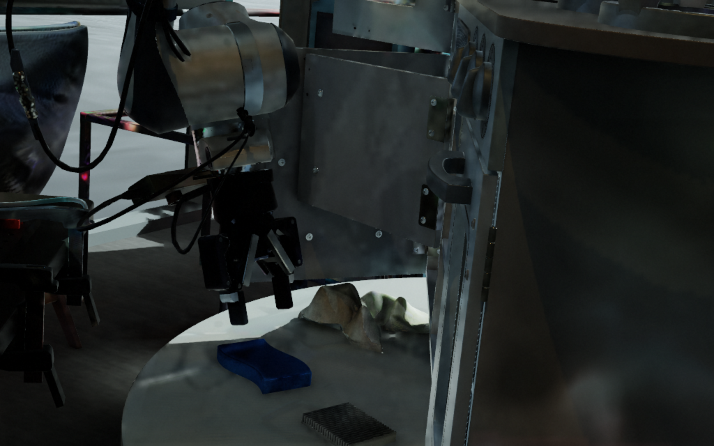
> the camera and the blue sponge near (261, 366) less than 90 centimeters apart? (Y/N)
N
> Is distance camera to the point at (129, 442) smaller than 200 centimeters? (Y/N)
Y
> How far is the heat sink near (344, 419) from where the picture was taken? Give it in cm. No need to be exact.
about 106 centimeters
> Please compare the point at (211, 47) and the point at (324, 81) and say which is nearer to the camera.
the point at (211, 47)
